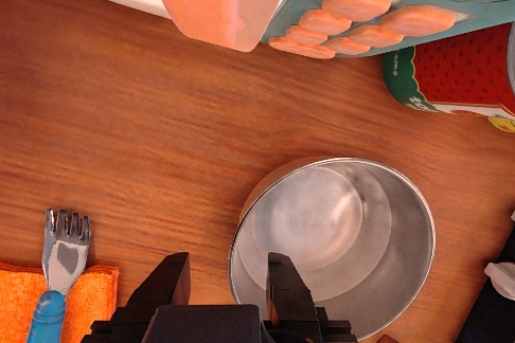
Prompt: Alignment to the blue handled fork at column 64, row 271, two components please: lateral and vertical. Answer in a sentence.
Response: Go 10.7 centimeters to the left and 2.0 centimeters down.

Prompt: For this image, determine the depth of point column 170, row 28. Tell me briefly.
Response: Depth: 15.9 centimeters.

Prompt: How far to the left or right of where the gripper is pointing is point column 42, row 116? Tell me briefly.
Response: Probably 11.1 centimeters to the left.

Prompt: Is point column 170, row 28 leftward or rightward of the gripper? Answer in a sentence.
Response: For point column 170, row 28, it's left.

Prompt: How much farther forward along the gripper's pointing direction is the blue handled fork than the fingertips? Tell me briefly.
Response: About 2.5 centimeters along the axis.

Prompt: Along the approach direction, how far is point column 42, row 116 past the fingertips? Answer in a sentence.
Response: I'd say 3.6 centimeters.

